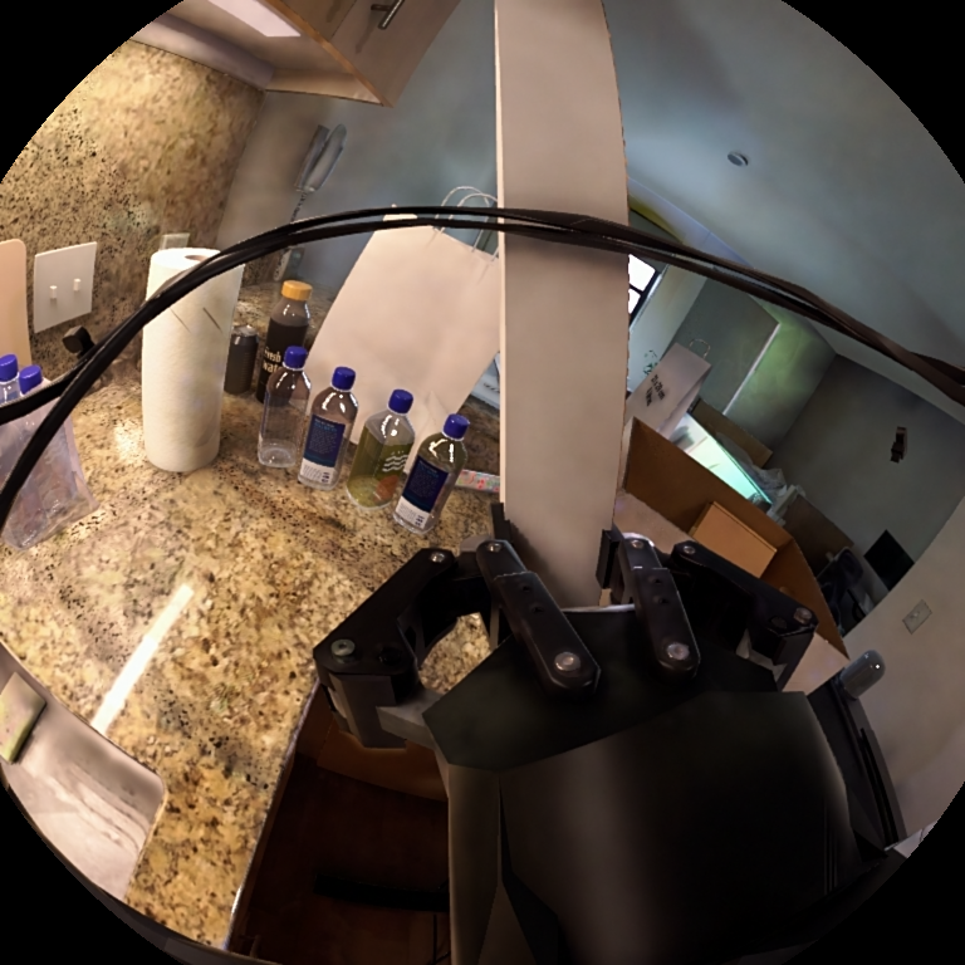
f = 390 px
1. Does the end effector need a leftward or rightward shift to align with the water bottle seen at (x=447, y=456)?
Left
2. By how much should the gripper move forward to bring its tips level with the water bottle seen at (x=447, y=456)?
31.9cm
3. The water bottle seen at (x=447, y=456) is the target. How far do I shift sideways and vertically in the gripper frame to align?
Left by 6.5cm, then down by 6.5cm
